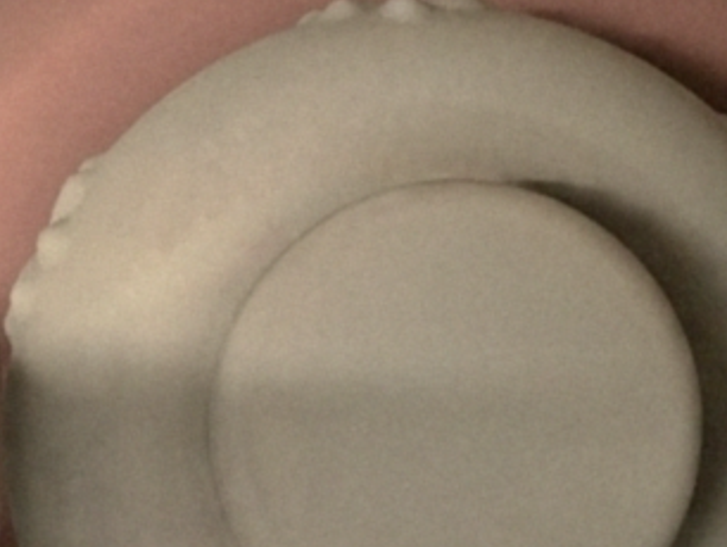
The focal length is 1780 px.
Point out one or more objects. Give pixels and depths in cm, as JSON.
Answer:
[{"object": "small beige disk", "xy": [511, 379], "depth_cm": 9.2}]

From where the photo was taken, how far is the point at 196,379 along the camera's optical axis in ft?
0.33

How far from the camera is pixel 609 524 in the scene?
3.60 inches

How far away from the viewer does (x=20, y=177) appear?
0.391 ft

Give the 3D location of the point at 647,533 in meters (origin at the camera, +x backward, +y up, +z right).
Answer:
(-0.092, -0.013, 0.015)

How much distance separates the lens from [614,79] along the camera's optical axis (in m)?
0.10

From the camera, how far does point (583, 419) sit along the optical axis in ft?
0.30

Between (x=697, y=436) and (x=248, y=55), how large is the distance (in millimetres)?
35

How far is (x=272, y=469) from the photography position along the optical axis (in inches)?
3.58

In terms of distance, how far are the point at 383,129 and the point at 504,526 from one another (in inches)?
0.97

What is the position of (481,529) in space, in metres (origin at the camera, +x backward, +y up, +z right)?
(-0.091, -0.013, 0.006)

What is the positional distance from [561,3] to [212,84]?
0.03m

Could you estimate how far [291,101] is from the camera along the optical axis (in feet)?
0.34

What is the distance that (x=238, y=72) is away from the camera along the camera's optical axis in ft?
0.34
